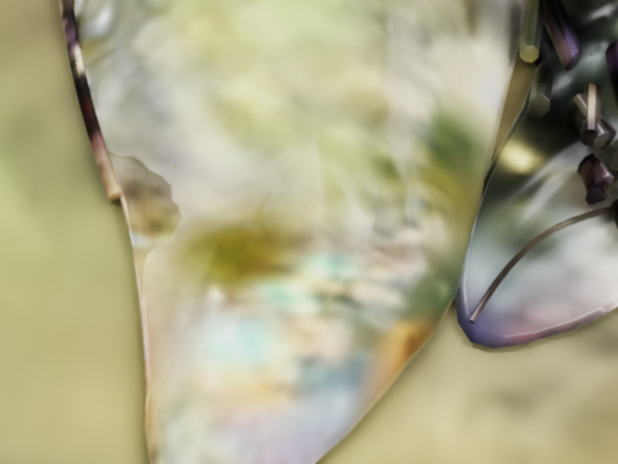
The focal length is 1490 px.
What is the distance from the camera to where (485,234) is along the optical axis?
361 mm

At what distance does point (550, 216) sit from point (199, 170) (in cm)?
8.6

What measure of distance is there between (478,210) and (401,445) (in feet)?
0.201

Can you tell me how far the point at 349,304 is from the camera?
0.339m

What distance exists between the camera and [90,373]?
13.51 inches

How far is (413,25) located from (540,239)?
60mm

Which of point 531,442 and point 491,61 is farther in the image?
point 491,61

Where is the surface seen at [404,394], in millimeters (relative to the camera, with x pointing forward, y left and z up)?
(348, -22, -38)

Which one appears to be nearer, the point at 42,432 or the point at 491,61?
the point at 42,432

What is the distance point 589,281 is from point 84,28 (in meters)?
0.138

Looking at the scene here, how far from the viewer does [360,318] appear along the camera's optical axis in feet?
1.114

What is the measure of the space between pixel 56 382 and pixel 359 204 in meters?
0.082

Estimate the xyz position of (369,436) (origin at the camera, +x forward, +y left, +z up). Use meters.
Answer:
(0.344, -0.014, -0.047)

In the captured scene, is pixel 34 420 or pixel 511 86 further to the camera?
pixel 511 86

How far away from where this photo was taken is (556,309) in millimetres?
356

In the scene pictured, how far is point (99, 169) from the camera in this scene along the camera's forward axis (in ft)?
1.174

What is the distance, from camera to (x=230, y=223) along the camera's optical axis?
13.91 inches

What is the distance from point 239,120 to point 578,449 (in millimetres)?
112

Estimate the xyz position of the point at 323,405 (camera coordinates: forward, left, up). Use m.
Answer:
(0.333, -0.003, -0.039)

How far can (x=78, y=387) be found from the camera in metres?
0.342

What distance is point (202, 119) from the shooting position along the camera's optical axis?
0.361m
